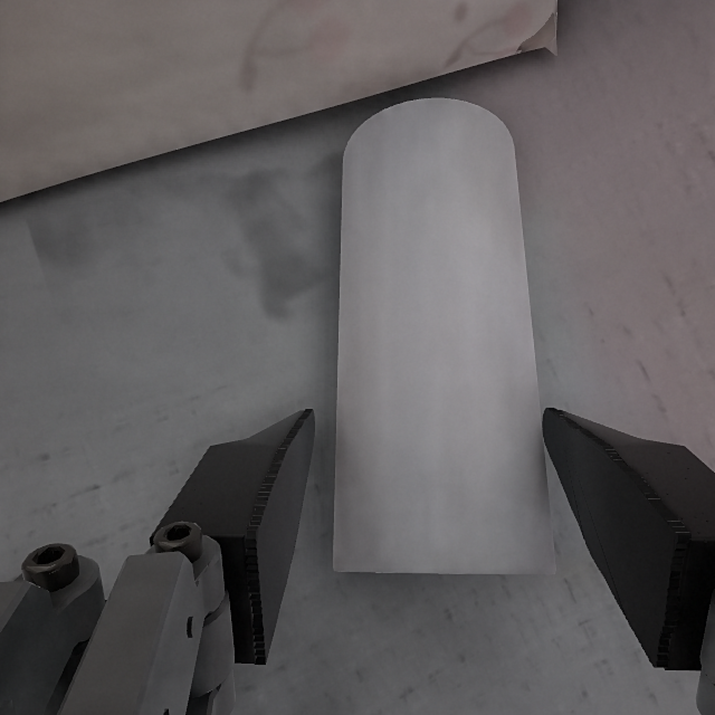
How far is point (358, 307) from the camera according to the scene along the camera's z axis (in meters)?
0.121

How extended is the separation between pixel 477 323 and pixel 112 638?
8.3cm

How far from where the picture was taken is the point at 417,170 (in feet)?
0.403

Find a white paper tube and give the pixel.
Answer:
[407, 499]

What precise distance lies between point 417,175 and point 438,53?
2.05 inches

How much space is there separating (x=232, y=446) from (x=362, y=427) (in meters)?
0.026

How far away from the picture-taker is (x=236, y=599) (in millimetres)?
74

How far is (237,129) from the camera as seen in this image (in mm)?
141

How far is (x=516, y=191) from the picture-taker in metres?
0.134

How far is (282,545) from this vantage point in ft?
0.294

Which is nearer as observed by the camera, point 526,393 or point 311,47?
point 526,393

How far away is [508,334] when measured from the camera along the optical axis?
113mm

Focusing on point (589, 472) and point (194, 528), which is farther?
point (589, 472)

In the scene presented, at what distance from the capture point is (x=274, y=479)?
0.278 ft

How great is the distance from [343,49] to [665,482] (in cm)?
11.9

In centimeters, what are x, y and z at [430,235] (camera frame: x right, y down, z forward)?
(1.5, -2.5, 11.7)

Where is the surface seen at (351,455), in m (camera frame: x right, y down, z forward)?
(-0.001, 0.019, 0.111)
